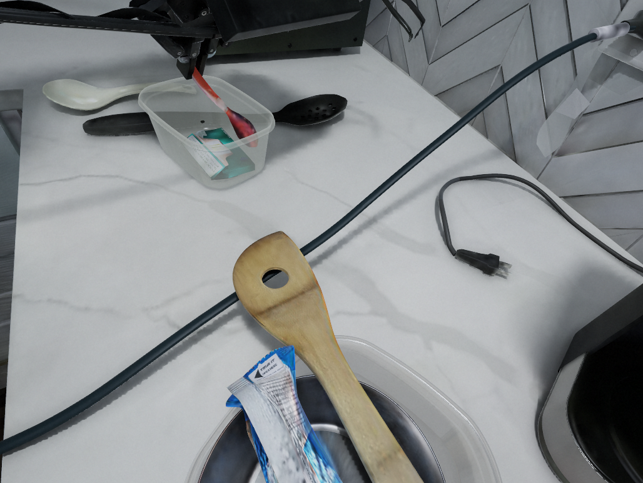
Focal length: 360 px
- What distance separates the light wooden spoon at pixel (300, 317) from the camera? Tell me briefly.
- Close to 9.8 inches.
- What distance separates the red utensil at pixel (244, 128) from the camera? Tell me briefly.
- Close to 16.2 inches.
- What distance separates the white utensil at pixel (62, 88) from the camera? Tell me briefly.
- Close to 19.9 inches.
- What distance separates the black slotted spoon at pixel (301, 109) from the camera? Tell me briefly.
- Close to 22.0 inches.
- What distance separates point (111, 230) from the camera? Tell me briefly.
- Close to 14.6 inches.
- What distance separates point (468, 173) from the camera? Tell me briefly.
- Close to 20.0 inches.
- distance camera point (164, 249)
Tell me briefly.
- Somewhere near 14.3 inches.
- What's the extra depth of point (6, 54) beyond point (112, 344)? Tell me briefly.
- Roughly 10.9 inches.
